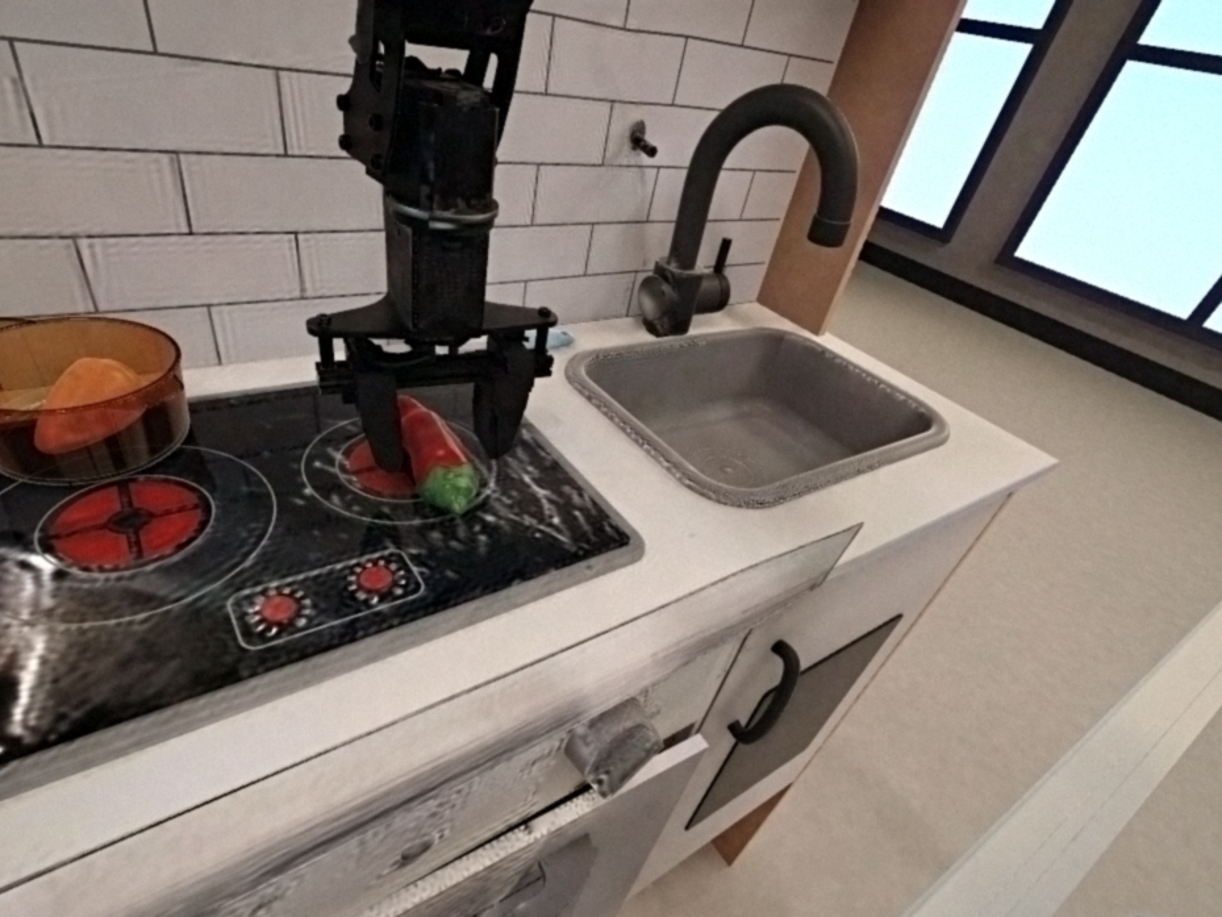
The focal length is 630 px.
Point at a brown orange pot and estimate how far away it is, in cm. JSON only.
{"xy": [12, 375], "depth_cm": 28.6}
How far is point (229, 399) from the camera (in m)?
0.331
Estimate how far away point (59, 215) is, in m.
0.285
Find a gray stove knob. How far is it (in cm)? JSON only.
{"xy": [614, 740], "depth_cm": 26.6}
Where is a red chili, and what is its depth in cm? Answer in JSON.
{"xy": [422, 440], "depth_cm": 29.3}
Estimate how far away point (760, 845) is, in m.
0.884
